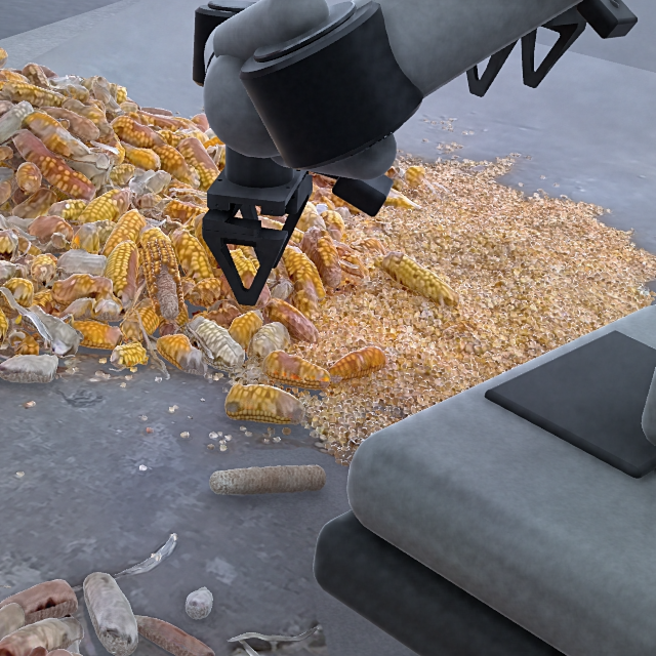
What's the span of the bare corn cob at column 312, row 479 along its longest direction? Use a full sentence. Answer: At full length, the bare corn cob at column 312, row 479 measures close to 0.11 m.
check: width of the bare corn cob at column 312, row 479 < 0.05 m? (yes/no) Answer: Yes
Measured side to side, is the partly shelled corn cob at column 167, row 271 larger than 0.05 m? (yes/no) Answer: No
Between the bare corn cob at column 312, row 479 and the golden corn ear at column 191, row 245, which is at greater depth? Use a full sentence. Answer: Of the bare corn cob at column 312, row 479 and the golden corn ear at column 191, row 245, the one with the larger depth is the golden corn ear.
